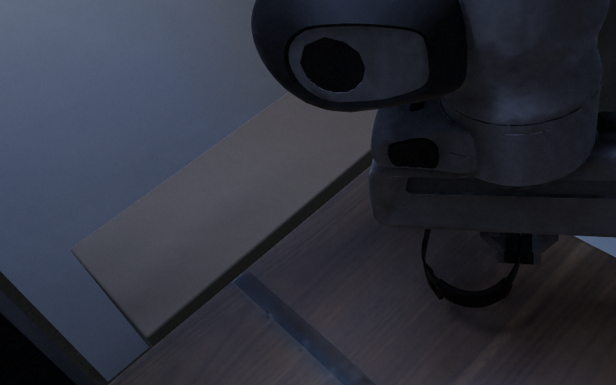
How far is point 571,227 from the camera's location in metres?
0.387

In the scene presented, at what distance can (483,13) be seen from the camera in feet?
0.881

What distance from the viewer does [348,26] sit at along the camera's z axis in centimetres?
27.3

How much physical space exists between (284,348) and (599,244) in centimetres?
91.1

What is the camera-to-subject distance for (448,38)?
274 mm

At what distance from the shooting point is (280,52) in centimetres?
29.8

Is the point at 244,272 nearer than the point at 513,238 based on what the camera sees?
No

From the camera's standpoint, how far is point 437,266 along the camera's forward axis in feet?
1.697

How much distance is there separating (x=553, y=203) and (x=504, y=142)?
8.4 centimetres

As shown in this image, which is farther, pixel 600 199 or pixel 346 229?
pixel 346 229

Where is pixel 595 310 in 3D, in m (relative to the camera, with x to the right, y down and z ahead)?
(0.218, 0.090, 0.453)

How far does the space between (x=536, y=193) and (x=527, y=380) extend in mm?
144

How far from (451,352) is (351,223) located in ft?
0.537

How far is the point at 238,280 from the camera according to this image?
1.843ft

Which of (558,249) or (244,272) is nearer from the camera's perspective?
(558,249)

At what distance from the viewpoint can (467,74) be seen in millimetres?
295

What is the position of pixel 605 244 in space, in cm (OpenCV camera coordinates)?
(59.1, 10.3, 118.4)

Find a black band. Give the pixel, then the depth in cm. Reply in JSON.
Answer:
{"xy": [475, 299], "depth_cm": 42.4}
